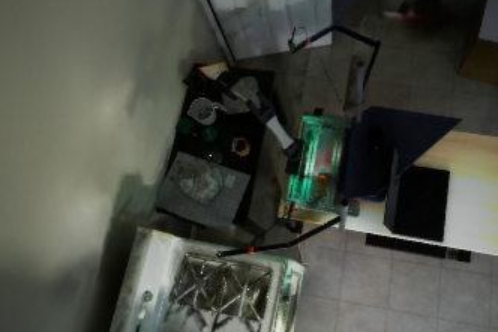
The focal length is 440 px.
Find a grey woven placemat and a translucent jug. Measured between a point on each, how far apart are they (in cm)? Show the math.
Grey woven placemat: pixel (234, 185), depth: about 237.1 cm
Translucent jug: pixel (203, 107), depth: about 249.8 cm
Difference in the image plane: about 47.5 cm
Depth difference = 249.8 - 237.1 = 12.7 cm
Straight-line distance = sqrt(difference in the image plane^2 + depth difference^2) = sqrt(47.5^2 + 12.7^2) = 49.2 cm
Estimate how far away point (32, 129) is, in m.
1.408
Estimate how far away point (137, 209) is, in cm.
218.5
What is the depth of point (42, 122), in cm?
145.0
